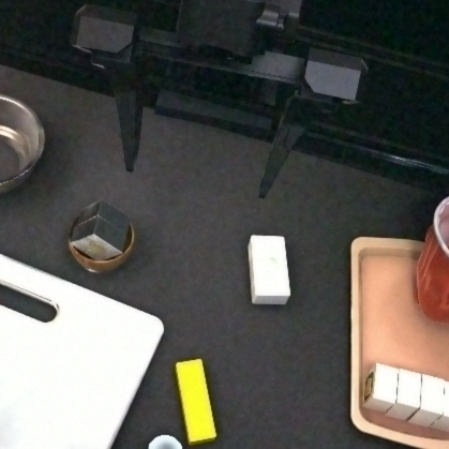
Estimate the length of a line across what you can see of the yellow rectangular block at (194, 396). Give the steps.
Physical size: about 7.6 cm
Edges: (188, 361), (202, 442)
Size in the image = sqrt((202 - 188)^2 + (442 - 361)^2) = 82 px
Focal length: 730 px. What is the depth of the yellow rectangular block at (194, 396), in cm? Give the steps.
Distance from the camera = focal length * physical size / size in the image = 730 * 7.6 / 82 = 67.7 cm
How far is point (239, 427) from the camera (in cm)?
67.3
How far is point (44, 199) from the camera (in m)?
0.789
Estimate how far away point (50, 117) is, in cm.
85.6
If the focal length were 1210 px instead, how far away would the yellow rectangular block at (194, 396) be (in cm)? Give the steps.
Distance from the camera = focal length * physical size / size in the image = 1210 * 7.6 / 82 = 112.1 cm
